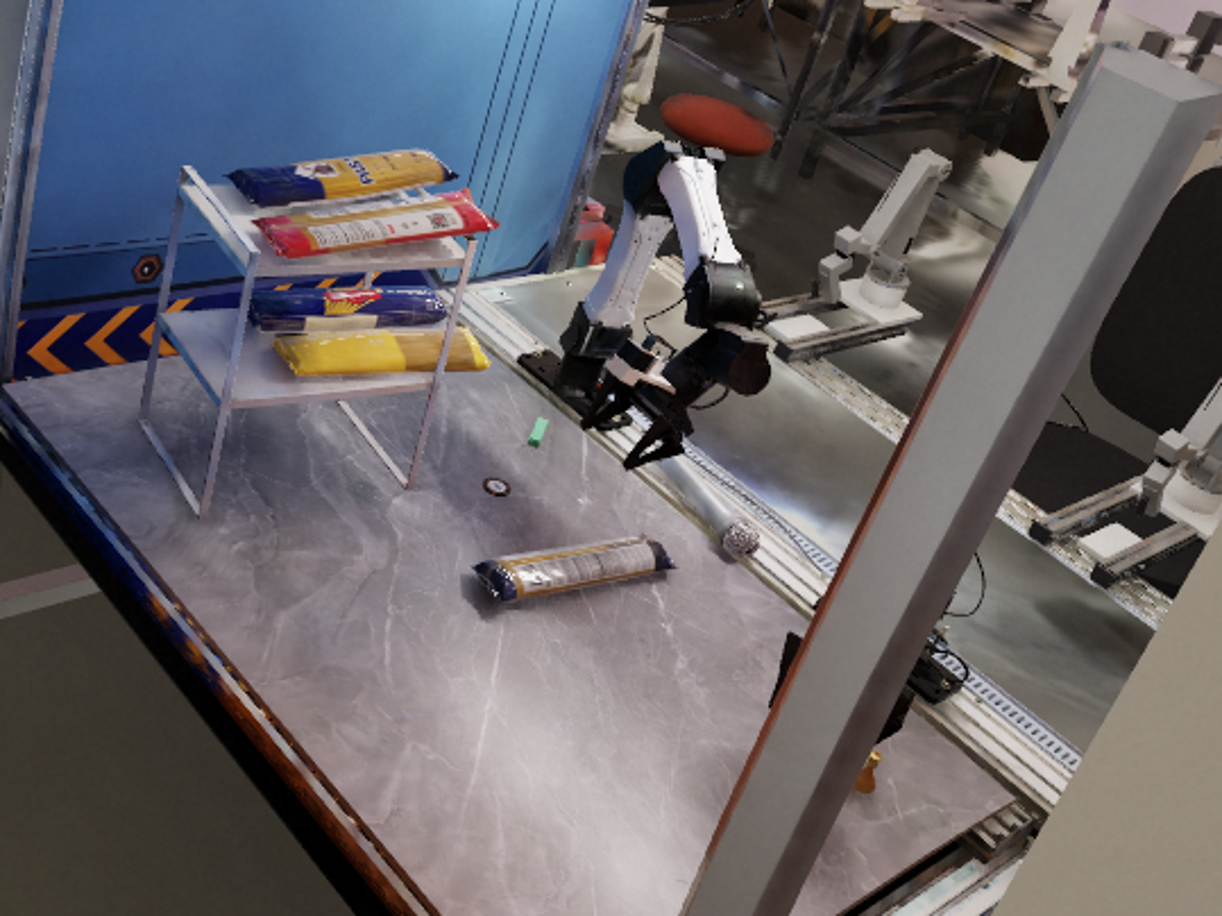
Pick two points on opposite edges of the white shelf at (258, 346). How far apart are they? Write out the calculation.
Actual span ≈ 35.7 cm
Endpoints: (154, 329), (441, 378)
Apparent span = √((441 - 154)² + (378 - 329)²) = 291 px
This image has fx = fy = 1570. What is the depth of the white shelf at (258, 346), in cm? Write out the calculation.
Depth = focal length × actual span / apparent span = 1570 × 35.7 / 291 = 192.6 cm
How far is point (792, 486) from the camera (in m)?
2.27
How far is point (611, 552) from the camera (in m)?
1.94
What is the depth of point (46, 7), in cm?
177.9
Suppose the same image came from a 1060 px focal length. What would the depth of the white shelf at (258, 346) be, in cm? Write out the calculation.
Depth = focal length × actual span / apparent span = 1060 × 35.7 / 291 = 130.0 cm
